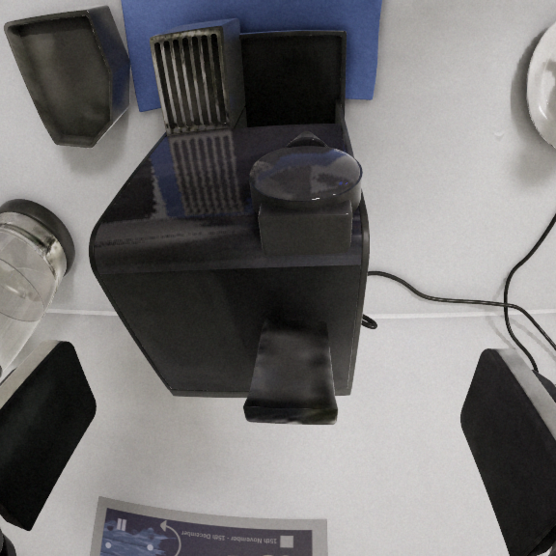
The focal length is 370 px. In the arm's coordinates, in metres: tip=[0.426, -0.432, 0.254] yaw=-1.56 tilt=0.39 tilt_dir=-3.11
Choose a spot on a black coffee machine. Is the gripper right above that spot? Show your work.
Black coffee machine: at (205, 268)
Going straight down, the gripper lands at: (297, 48)
Gap right in the image ≈ -0.049 m
Gap up in the image ≈ -0.070 m
Image right, in the arm's axes = (cos(yaw), sin(yaw)) = (cos(-1.56), sin(-1.56)) = (0.011, -1.000)
Image up, in the arm's axes = (-sin(yaw), cos(yaw)) = (1.000, 0.011)
Move = gap right × image right + gap up × image up = -0.049 × (0.011, -1.000) + (-0.070) × (1.000, 0.011) = (-0.071, 0.048) m
Goal = tip + move = (0.426, -0.432) + (-0.071, 0.048) = (0.355, -0.384) m
Distance to move = √((-0.071)² + 0.048²) = 0.086 m
Lined up (within 0.02 m)? 0.086 ≥ 0.02, so no
